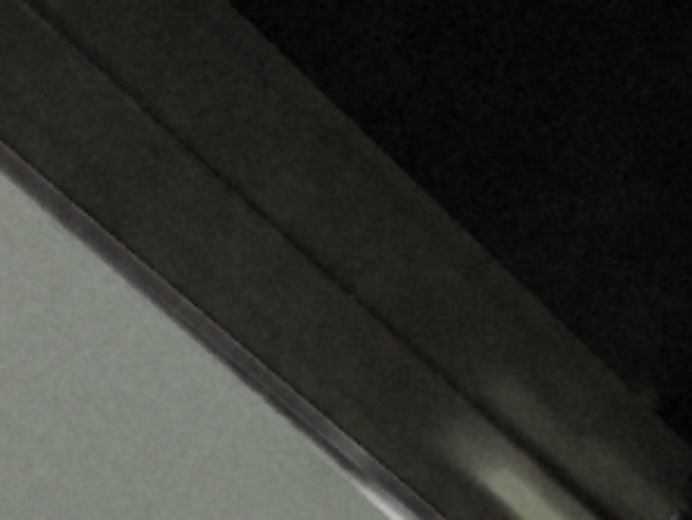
<question>What's the range from the camera to the surface at (659,54) (inches)?</question>
<answer>Roughly 14.4 in.</answer>
<question>Where along the depth axis is the surface at (652,192), counting from the camera (inches)?</question>
<answer>Roughly 14.2 in.</answer>
<question>Is the surface at (518,108) less than 9 in from the camera? Write 1 for yes and 0 for no.</question>
<answer>0</answer>
